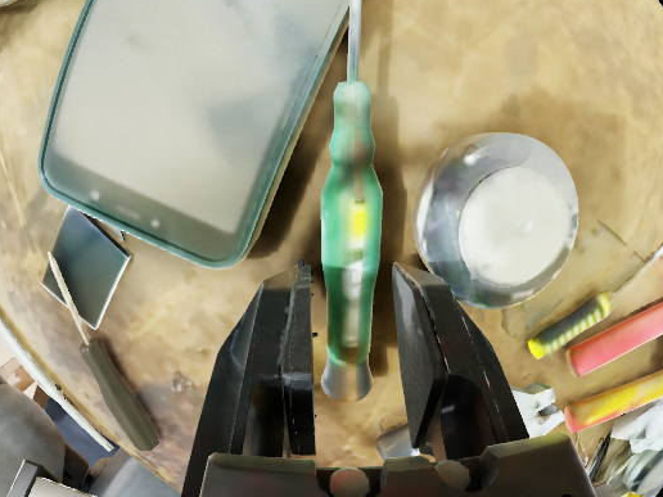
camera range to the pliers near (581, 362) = 118 millimetres
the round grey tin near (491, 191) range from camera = 92 millimetres
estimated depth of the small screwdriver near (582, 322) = 116 millimetres
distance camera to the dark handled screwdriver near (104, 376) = 118 millimetres
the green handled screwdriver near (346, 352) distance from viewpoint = 107 millimetres
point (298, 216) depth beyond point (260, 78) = 26 millimetres
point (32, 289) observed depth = 119 millimetres
